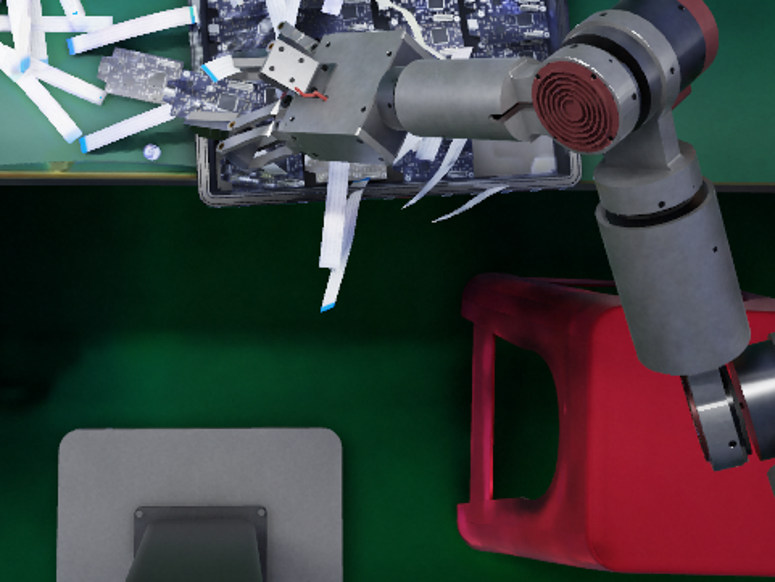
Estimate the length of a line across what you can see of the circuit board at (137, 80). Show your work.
Physical size ≈ 4.1 cm
Edge pixels: (134, 98), (143, 53)
Size in pixels = √((143 - 134)² + (98 - 53)²) = 46 px
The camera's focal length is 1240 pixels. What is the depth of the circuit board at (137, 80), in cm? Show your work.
Depth = focal length × physical size / size in pixels = 1240 × 4.1 / 46 = 110.5 cm
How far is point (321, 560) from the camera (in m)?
1.846
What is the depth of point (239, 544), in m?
1.613
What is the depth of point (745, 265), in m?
1.986
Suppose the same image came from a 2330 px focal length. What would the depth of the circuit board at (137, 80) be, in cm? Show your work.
Depth = focal length × physical size / size in pixels = 2330 × 4.1 / 46 = 207.7 cm
